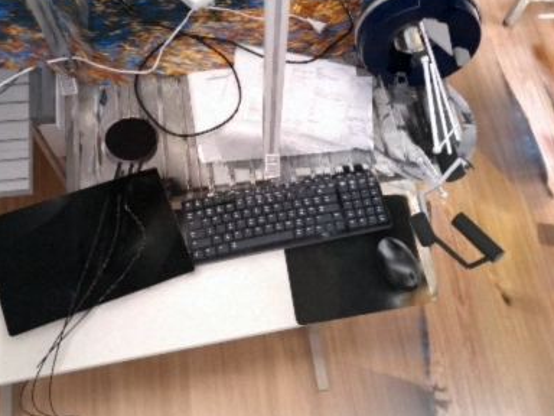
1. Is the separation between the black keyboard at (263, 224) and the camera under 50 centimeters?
No
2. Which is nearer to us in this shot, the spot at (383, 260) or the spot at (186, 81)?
spot at (383, 260)
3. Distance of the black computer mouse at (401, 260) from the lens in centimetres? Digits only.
106.7
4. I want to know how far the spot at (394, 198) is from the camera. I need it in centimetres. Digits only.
116.5
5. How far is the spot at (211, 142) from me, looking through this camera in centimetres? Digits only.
118.6
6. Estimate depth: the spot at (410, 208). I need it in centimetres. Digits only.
116.1
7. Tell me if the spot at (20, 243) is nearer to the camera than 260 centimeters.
Yes
